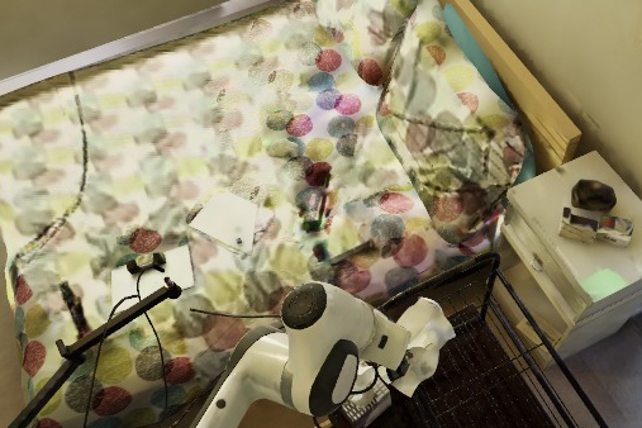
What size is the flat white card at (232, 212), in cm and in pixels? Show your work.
Real size ≈ 19.7 cm
Edges: (219, 240), (240, 197)
Size in the image = √((240 − 219)² + (240 − 197)²) = 48 px
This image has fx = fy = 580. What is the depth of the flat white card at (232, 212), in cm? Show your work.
Distance = focal length × real size ÷ size in the image = 580 × 19.7 ÷ 48 = 238.0 cm
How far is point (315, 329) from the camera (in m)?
0.756
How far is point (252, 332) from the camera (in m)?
0.841
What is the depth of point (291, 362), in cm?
77.3
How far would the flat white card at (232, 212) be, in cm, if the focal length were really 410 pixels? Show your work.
Distance = focal length × real size ÷ size in the image = 410 × 19.7 ÷ 48 = 168.3 cm
